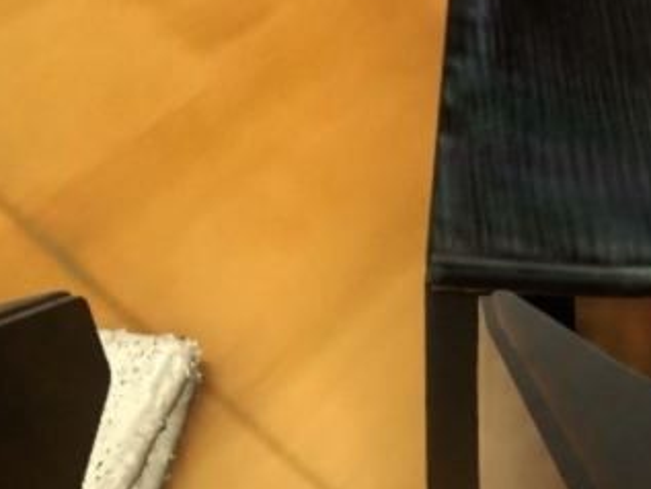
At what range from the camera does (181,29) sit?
36.5 centimetres

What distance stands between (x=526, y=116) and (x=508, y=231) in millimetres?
21

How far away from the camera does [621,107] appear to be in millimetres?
151

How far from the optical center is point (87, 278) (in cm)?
30.8

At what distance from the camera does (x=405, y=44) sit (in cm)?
35.4

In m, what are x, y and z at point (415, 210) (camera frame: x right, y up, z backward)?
(0.026, 0.010, -0.313)

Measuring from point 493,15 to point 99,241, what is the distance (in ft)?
0.58

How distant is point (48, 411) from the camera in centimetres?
8.7

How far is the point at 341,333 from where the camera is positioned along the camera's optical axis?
0.953 ft

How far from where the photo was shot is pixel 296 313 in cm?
29.5

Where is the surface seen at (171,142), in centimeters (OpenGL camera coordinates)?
(-4.6, 3.1, -33.5)

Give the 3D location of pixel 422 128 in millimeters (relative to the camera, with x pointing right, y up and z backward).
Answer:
(29, 35, -331)

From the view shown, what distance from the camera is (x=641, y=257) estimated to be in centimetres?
13.5

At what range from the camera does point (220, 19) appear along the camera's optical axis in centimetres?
36.7
